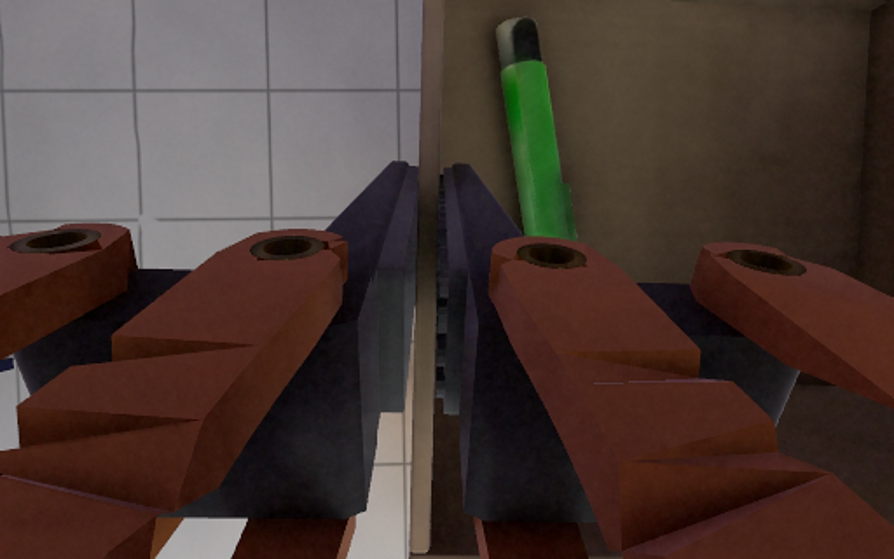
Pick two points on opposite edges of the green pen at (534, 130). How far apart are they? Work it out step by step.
Physical size ~ 2.0 cm
Endpoints: (510, 134), (554, 127)
Size in pixels = sqrt((554 - 510)**2 + (134 - 127)**2) = 45 px
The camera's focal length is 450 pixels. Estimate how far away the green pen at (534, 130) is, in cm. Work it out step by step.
Distance from the camera = focal length * physical size / size in pixels = 450 * 2.0 / 45 = 20.0 cm
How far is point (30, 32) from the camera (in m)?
1.176
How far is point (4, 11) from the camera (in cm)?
117.2
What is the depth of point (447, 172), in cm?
10.0
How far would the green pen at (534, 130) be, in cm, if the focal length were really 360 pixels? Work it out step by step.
Distance from the camera = focal length * physical size / size in pixels = 360 * 2.0 / 45 = 16.0 cm
